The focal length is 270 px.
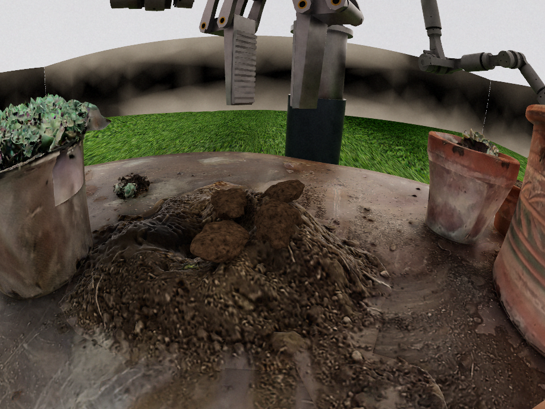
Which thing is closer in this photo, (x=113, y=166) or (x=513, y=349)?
(x=513, y=349)

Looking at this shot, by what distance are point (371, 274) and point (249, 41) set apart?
0.194m

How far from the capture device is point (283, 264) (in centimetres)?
16.7

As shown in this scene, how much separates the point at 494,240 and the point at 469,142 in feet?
0.455

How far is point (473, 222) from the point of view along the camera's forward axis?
0.217 metres

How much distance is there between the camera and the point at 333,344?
137 mm

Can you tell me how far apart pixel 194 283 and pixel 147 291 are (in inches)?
1.27

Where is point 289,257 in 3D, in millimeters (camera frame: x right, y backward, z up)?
(11, -167, -34)

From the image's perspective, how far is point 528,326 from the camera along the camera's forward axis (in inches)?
4.52

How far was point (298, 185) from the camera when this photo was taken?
221mm

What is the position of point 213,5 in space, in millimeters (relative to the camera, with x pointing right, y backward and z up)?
(-44, -150, 142)

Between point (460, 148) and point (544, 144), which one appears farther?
point (460, 148)

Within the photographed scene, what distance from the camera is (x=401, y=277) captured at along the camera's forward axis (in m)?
0.193

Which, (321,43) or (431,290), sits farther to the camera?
(431,290)

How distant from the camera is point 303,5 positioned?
11.8cm

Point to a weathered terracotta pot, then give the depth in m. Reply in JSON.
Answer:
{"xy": [470, 167], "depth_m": 0.191}

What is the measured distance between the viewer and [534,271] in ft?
0.389

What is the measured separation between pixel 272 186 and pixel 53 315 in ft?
0.673
